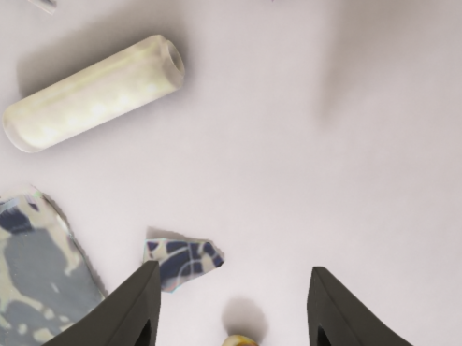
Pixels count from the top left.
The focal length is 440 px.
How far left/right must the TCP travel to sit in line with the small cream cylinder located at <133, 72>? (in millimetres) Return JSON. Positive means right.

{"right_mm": -29}

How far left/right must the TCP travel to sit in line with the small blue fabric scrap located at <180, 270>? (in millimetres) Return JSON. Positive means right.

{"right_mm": -21}

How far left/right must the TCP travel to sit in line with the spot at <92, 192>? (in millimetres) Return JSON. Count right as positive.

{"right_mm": -51}

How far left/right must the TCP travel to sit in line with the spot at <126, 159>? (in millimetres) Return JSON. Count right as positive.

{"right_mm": -37}

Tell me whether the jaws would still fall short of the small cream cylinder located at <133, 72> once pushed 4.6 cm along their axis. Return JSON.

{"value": false}

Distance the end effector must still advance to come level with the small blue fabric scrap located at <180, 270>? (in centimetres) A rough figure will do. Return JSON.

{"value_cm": 4}

